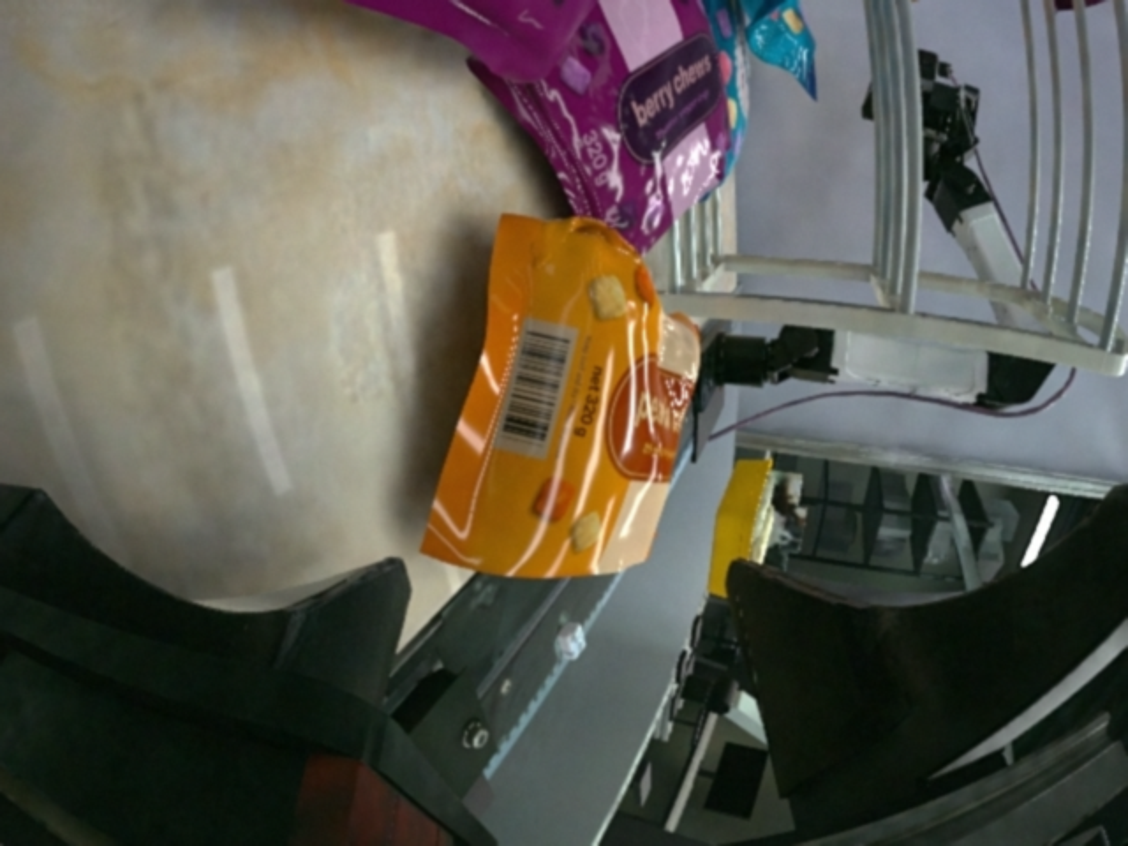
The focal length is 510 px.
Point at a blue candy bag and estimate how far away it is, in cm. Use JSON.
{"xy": [788, 27], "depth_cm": 27.5}
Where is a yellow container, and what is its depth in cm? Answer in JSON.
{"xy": [744, 478], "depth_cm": 92.6}
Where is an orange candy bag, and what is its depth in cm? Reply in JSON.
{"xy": [598, 400], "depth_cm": 17.6}
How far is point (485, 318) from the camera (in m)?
0.20
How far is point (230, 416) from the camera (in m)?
0.11
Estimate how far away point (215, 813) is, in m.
0.01
